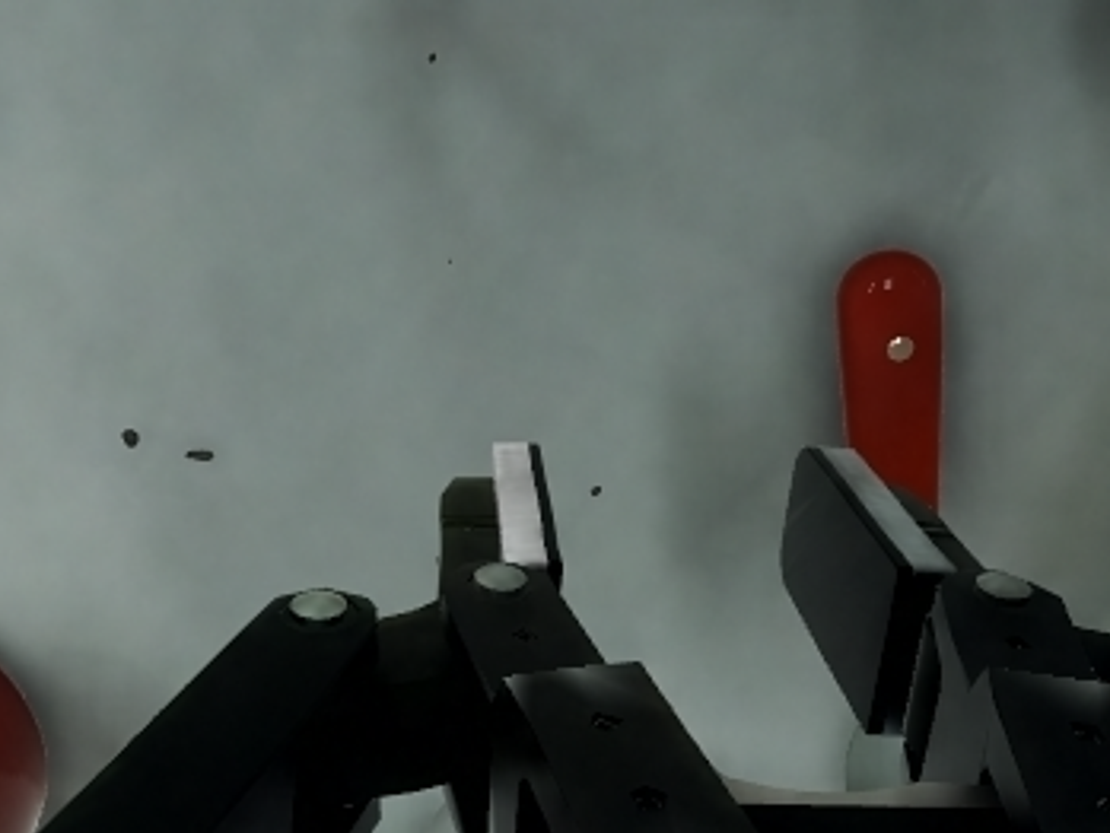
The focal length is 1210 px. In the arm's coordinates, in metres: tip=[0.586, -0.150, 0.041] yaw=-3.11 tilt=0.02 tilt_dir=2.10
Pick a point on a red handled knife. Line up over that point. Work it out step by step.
Red handled knife: pixel (898, 344)
Spot straight below the gripper: (598, 356)
Offset right in the image ≈ 0.051 m
Offset up in the image ≈ 0.007 m
Image right, in the arm's axes = (cos(yaw), sin(yaw)) = (cos(-3.11), sin(-3.11)) = (-1.000, -0.032)
Image up, in the arm's axes = (-sin(yaw), cos(yaw)) = (0.032, -1.000)
Move = offset right × image right + offset up × image up = 0.051 × (-1.000, -0.032) + 0.007 × (0.032, -1.000) = (-0.051, -0.009) m
New position = tip + move = (0.586, -0.150) + (-0.051, -0.009) = (0.535, -0.159) m
Distance to move = √((-0.051)² + (-0.009)²) = 0.052 m
Lined up to begin with (within 0.02 m)? 0.052 ≥ 0.02, so no
